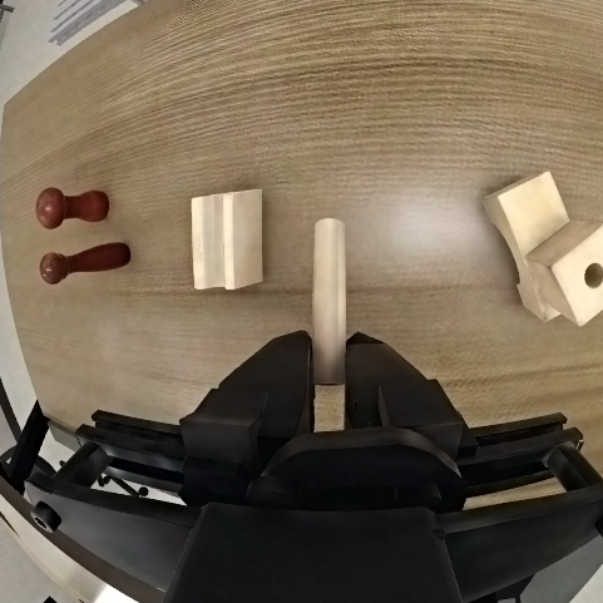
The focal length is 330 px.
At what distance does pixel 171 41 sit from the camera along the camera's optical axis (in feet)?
0.549

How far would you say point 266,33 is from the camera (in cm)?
15.0

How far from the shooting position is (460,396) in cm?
17.3

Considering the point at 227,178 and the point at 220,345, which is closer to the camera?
the point at 227,178

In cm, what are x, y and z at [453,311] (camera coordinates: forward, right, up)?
(16.3, 8.0, -0.6)

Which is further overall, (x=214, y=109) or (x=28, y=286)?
(x=28, y=286)

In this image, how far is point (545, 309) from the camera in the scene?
0.120 m

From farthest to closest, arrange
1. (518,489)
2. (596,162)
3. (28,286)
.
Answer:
1. (28,286)
2. (518,489)
3. (596,162)

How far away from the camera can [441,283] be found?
0.161 meters

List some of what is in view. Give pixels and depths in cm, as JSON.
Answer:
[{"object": "wooden dowel", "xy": [322, 337], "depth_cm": 8.5}, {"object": "dark red bowling pin", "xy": [105, 256], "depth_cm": 19.1}, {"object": "grooved wooden block", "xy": [228, 231], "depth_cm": 15.0}, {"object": "wooden cube", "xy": [573, 270], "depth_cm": 8.8}]

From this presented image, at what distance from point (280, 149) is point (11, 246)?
34.0cm

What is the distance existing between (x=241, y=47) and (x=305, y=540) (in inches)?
8.78

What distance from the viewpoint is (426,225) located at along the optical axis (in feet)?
0.510

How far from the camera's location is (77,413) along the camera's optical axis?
298mm

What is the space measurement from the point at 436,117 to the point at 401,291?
0.094m

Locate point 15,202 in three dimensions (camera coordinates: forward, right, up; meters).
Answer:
(0.257, -0.318, 0.098)

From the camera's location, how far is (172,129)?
7.19 inches

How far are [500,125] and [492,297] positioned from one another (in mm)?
92
